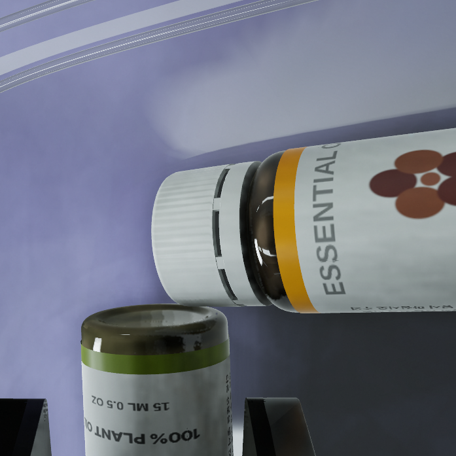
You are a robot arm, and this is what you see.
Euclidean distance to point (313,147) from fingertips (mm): 50
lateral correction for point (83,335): left
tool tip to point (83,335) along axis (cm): 1.1
